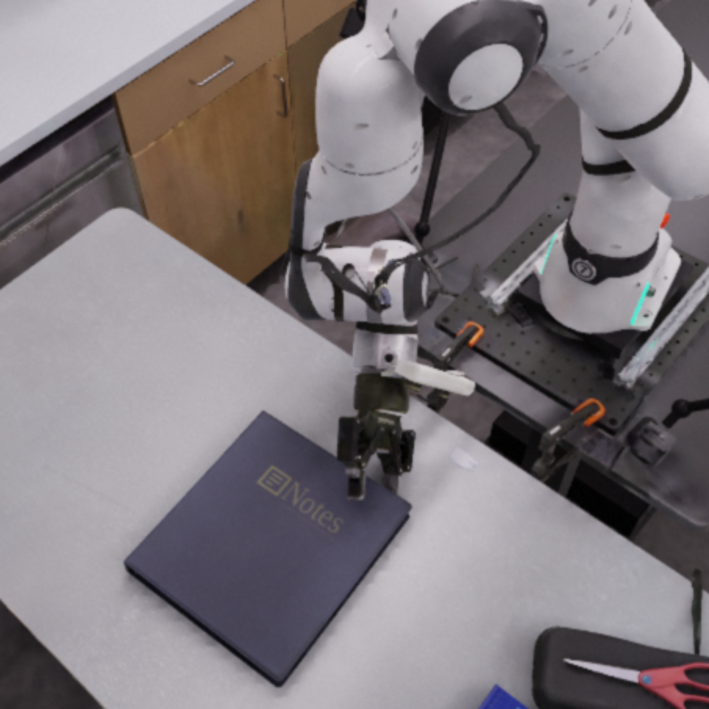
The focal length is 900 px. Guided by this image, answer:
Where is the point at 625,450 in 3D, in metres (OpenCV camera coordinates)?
(0.362, 0.130, 1.225)

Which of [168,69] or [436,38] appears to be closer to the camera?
[436,38]

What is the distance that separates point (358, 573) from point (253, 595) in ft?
0.452

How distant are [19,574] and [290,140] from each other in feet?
4.351

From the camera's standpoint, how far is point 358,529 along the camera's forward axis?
1187mm

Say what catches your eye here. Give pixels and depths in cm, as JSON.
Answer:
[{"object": "black zippered case", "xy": [637, 708], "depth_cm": 102.7}, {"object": "dark blue binder", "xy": [269, 501], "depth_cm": 120.9}]

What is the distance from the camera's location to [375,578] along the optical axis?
1.180 m

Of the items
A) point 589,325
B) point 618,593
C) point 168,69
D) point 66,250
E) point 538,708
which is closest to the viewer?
point 538,708

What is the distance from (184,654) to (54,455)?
369 mm

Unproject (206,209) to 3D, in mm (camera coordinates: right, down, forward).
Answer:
(-343, -335, 2059)

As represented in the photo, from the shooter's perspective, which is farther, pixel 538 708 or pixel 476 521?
pixel 476 521

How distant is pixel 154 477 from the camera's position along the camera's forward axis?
127.1 centimetres

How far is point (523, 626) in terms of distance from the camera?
114.1 centimetres

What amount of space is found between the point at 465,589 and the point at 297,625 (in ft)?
0.741

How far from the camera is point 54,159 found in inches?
63.92

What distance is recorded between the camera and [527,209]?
4.927 feet

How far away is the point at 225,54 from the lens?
183.9 cm

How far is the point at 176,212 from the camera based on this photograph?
1980 mm
